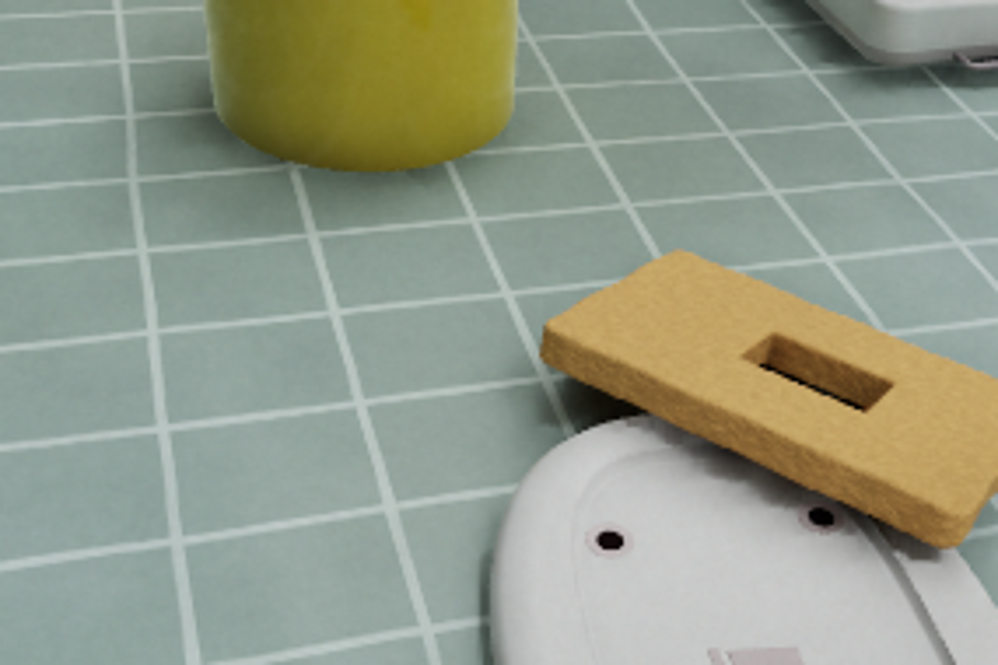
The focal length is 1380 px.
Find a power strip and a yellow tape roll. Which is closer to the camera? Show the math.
Power strip: pixel (912, 5), depth ≈ 49.5 cm
Yellow tape roll: pixel (348, 71), depth ≈ 40.5 cm
Depths: 40.5 < 49.5
Closer: yellow tape roll
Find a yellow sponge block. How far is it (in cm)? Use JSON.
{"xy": [901, 463], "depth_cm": 31.2}
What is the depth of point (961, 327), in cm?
39.5
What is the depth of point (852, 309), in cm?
39.7
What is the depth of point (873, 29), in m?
0.503
